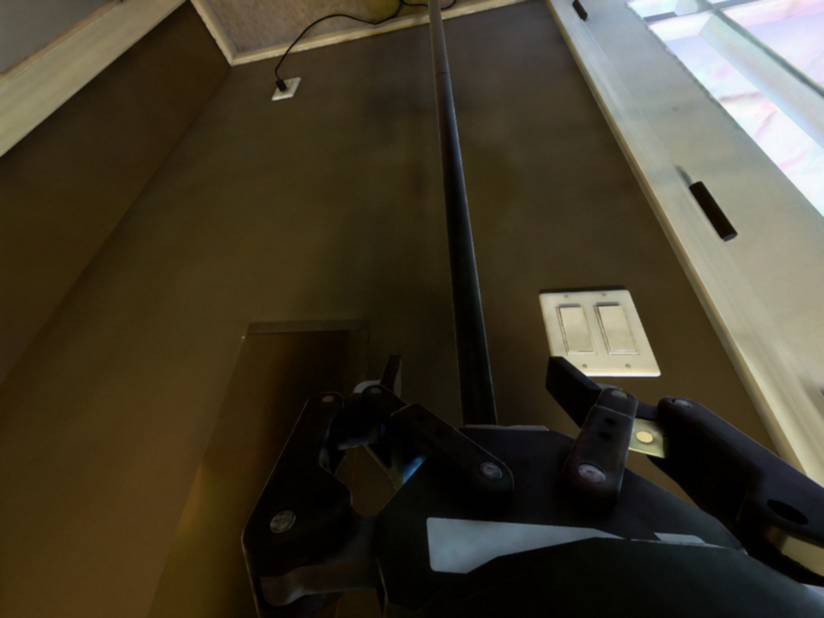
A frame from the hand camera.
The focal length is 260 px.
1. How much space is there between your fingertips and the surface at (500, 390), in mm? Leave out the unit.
182
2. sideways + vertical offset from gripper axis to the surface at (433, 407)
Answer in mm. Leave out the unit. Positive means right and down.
(-16, 127)
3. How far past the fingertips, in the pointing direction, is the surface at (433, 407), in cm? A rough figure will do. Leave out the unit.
13
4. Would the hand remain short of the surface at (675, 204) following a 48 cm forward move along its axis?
No.
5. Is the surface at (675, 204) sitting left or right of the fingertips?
right
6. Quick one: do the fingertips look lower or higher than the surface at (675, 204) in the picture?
Lower.
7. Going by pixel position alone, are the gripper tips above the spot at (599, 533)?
Yes.
